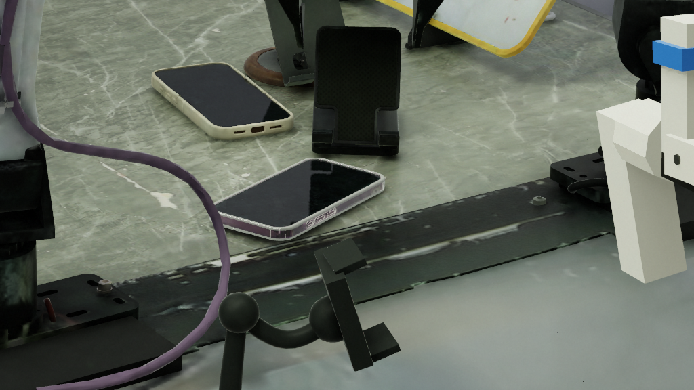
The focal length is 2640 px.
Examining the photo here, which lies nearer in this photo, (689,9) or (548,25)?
(689,9)

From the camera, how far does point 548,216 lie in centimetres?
204.5

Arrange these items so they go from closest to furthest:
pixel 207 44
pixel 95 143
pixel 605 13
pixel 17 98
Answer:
pixel 17 98 < pixel 95 143 < pixel 207 44 < pixel 605 13

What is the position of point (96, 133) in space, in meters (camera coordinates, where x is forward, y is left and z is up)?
(2.191, 0.207, 0.051)

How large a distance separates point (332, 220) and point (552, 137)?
0.266m

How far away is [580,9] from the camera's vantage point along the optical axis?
2.536m

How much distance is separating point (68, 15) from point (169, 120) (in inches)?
11.65

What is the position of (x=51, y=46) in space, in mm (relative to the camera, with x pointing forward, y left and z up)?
(2391, 267, 134)

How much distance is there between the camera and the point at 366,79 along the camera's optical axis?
215.2cm

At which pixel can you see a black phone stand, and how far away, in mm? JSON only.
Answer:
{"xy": [339, 97], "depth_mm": 2150}

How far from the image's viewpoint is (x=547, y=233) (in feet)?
6.605

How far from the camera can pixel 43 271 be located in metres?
1.926

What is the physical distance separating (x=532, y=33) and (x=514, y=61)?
0.078 meters

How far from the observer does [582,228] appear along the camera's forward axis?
6.640 feet

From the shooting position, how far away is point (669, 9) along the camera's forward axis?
80.48 inches

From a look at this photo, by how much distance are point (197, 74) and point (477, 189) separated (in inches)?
12.57

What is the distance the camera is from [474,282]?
192.8 centimetres

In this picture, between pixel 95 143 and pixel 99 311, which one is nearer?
pixel 99 311
